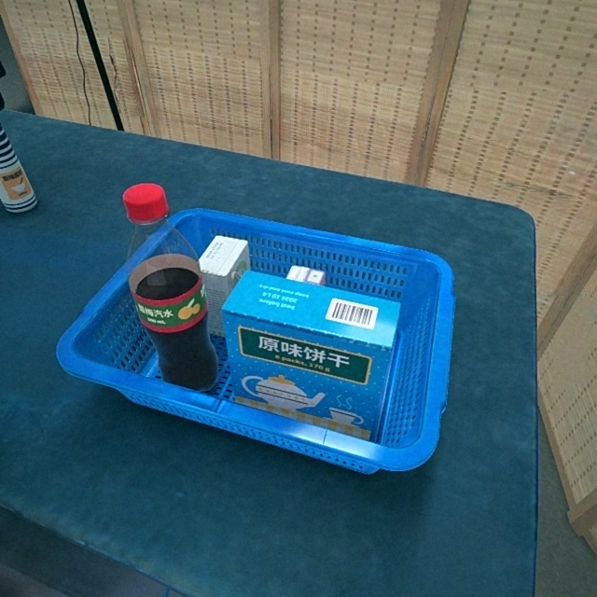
Operator: what is distance of the cola bottle at x=155, y=249 to the camera
Robot: 13.7 inches
Operator: In terms of distance from the camera, by what margin does point x=576, y=223 exceed the blue basket at x=425, y=280?
Robot: 25.4 inches
Operator: Which is nearer to the camera, would you say: point x=192, y=13 or point x=457, y=79?
Robot: point x=457, y=79
Operator: Find the distance between the cola bottle at x=155, y=249 and the blue basket at x=425, y=280.
Robot: 12.0 inches
Operator: What's nearer the camera in this picture, point x=505, y=493 or point x=466, y=127?
Robot: point x=505, y=493
Operator: Looking at this photo, what's the depth of point x=198, y=4?
Robot: 52.0 inches
